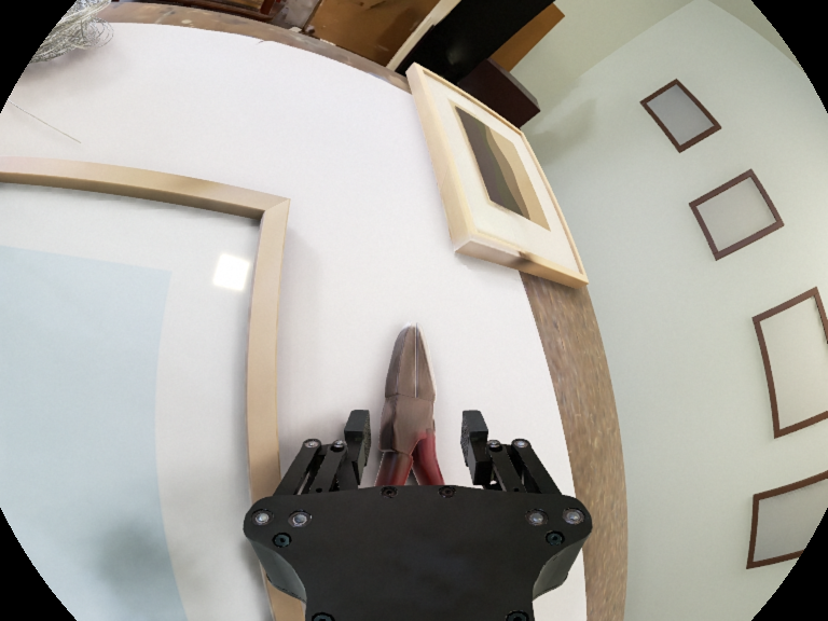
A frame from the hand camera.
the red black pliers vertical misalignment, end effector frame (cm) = up 0.5
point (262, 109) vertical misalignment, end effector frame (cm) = up 18.0
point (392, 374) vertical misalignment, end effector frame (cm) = up 1.7
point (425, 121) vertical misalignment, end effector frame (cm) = up 20.6
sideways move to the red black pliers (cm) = left 0.8
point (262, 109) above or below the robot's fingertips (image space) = above
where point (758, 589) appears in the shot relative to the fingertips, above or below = below
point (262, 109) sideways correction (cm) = left 10.4
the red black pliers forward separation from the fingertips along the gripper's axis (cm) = 1.2
